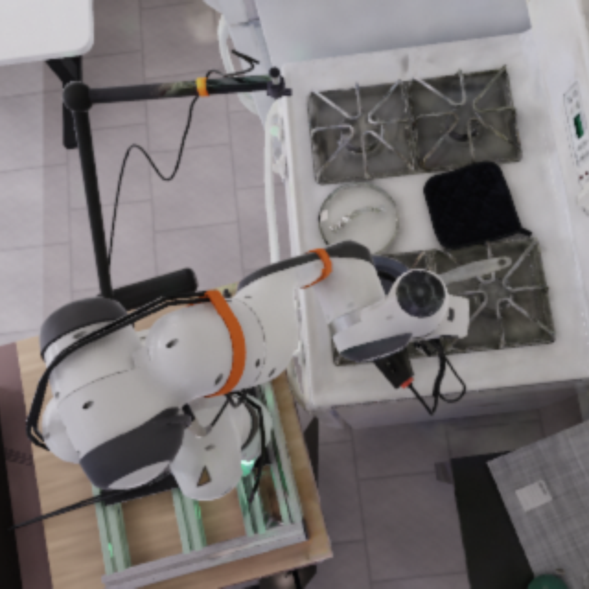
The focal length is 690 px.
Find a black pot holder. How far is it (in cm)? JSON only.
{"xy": [479, 194], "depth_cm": 144.2}
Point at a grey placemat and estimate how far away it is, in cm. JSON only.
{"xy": [586, 512], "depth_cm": 143.6}
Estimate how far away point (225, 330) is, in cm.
75.9
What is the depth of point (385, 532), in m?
2.16
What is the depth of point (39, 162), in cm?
253.9
